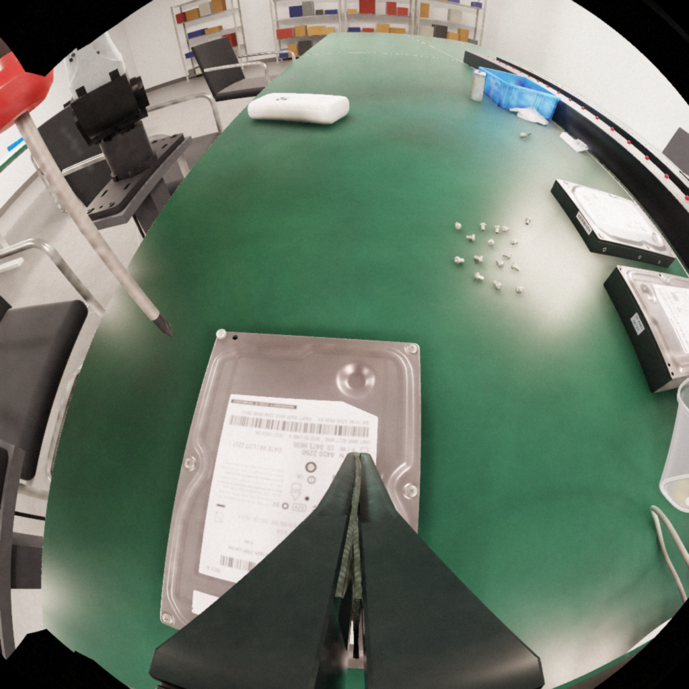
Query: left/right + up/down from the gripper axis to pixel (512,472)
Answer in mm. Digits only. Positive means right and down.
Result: 80, 40
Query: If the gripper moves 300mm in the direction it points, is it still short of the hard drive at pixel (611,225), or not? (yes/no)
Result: no
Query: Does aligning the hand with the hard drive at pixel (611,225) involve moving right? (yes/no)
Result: yes
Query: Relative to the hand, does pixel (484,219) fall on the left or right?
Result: right
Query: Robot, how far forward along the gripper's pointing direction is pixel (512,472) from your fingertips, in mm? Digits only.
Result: 30
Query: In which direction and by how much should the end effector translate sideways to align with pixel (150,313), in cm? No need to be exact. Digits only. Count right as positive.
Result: -8
